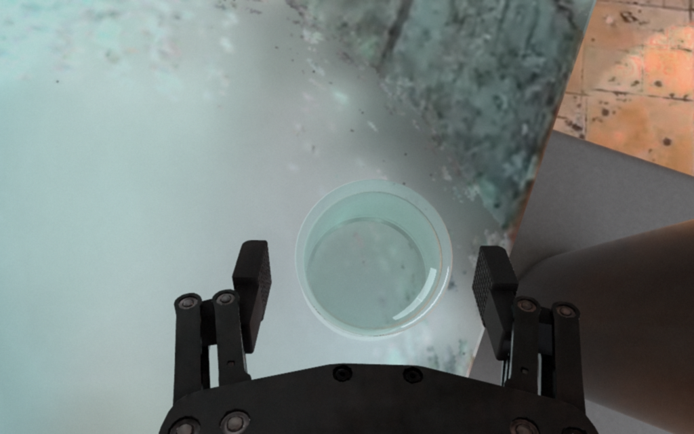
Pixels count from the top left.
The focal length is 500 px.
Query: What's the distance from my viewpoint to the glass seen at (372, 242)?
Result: The depth is 16.3cm.
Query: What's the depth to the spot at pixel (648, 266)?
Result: 34.8cm, roughly.
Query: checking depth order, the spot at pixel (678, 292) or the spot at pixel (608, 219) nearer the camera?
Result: That's the spot at pixel (678, 292).
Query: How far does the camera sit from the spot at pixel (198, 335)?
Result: That's 12.9cm.
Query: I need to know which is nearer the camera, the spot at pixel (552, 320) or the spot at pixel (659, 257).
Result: The nearer one is the spot at pixel (552, 320).
